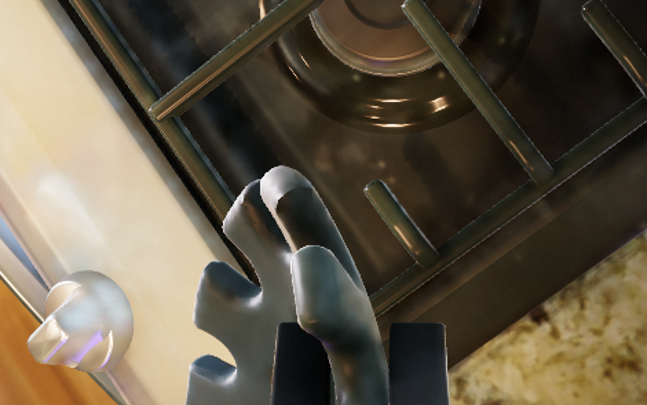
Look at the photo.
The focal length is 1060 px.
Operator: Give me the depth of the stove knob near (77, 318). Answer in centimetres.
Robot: 47.5 cm.
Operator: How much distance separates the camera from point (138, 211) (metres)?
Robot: 0.489 m.
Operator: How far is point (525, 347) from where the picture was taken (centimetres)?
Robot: 45.8 cm.
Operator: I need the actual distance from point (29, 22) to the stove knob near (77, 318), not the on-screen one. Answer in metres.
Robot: 0.143 m.
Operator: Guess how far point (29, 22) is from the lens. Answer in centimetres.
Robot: 50.4 cm.
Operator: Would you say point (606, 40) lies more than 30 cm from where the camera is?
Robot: Yep.
